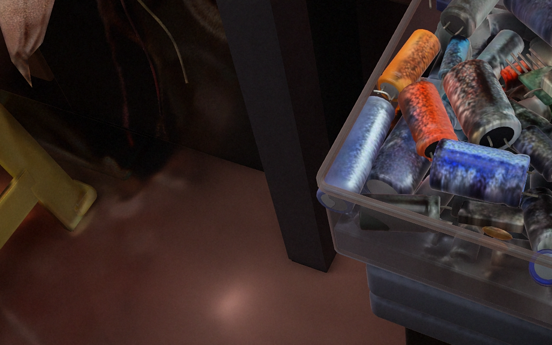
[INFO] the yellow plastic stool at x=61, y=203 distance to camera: 114.9 cm.
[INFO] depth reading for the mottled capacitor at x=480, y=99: 25.2 cm.
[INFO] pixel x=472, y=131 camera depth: 25.0 cm.
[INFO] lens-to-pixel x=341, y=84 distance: 93.4 cm.
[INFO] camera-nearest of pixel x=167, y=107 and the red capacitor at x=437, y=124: The red capacitor at x=437, y=124.
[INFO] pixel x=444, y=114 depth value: 26.2 cm.
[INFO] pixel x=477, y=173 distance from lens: 24.2 cm.
